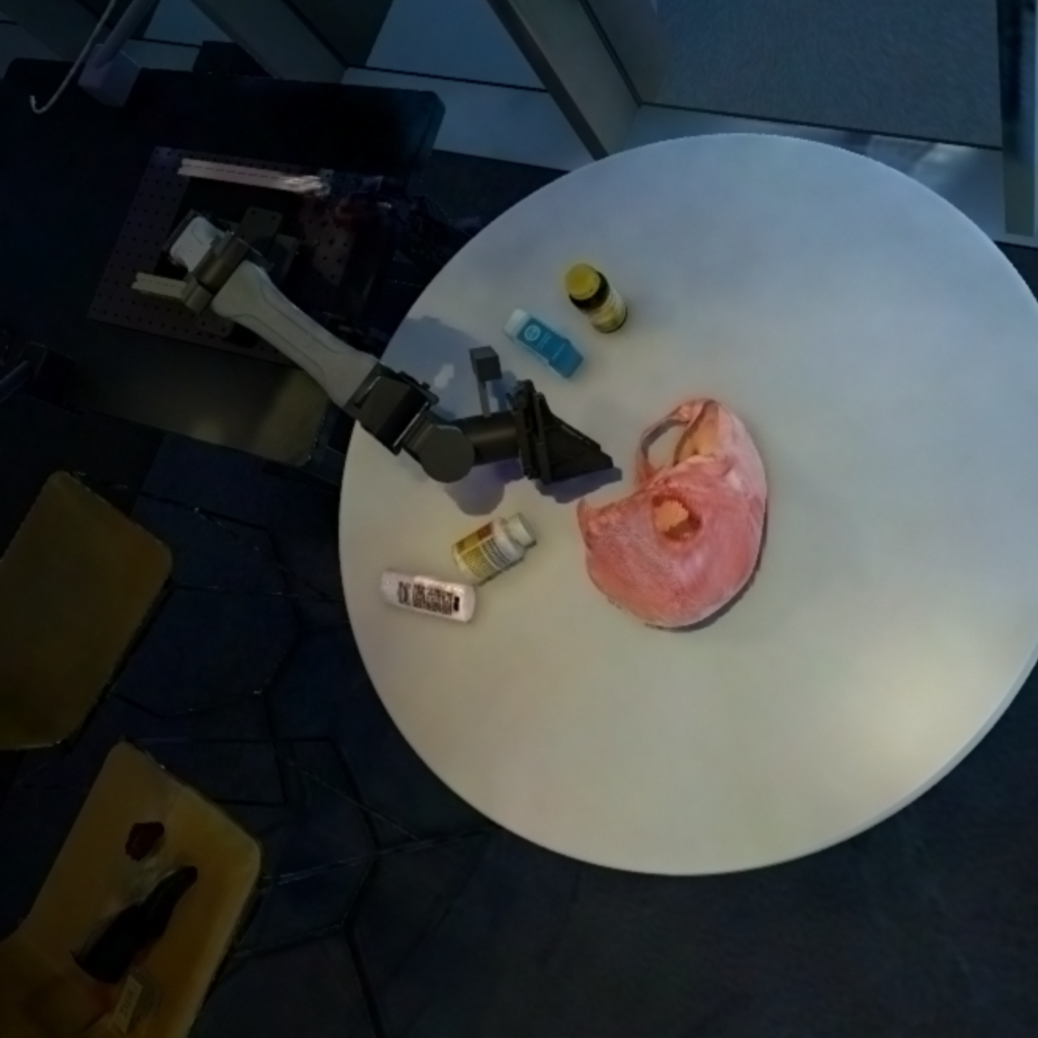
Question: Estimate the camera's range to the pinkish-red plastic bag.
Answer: 1.05 metres

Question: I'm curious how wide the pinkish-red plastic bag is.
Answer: 0.24 metres

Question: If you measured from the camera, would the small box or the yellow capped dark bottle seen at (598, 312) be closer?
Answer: the yellow capped dark bottle

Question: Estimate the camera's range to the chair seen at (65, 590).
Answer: 2.04 metres

